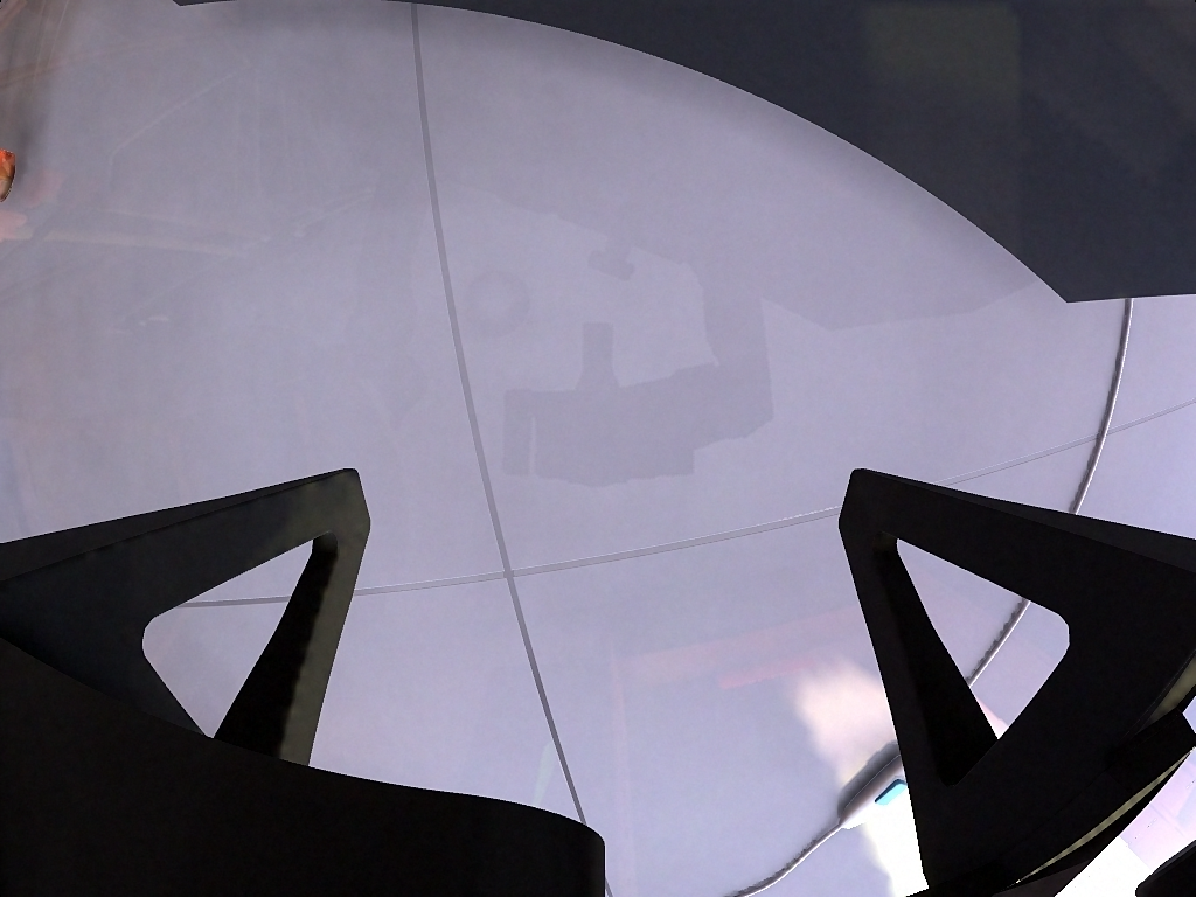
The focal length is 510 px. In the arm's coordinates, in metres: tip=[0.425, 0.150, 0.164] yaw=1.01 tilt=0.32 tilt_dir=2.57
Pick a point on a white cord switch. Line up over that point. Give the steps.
White cord switch: at (855, 812)
Where the gripper would land: (600, 430)
Gap right in the picture ≈ 0.160 m
Gap up in the picture ≈ -0.236 m
Picture right, in the arm's axes = (cos(yaw), sin(yaw)) = (cos(1.01), sin(1.01)) = (0.532, 0.847)
Picture up, in the arm's axes = (-sin(yaw), cos(yaw)) = (-0.847, 0.532)
Move = gap right × picture right + gap up × picture up = 0.160 × (0.532, 0.847) + (-0.236) × (-0.847, 0.532) = (0.285, 0.010) m
Goal = tip + move = (0.425, 0.150) + (0.285, 0.010) = (0.710, 0.160) m
Length of the move = √(0.285² + 0.010²) = 0.285 m
Already lined up (within 0.02 m)? 0.285 ≥ 0.02, so no
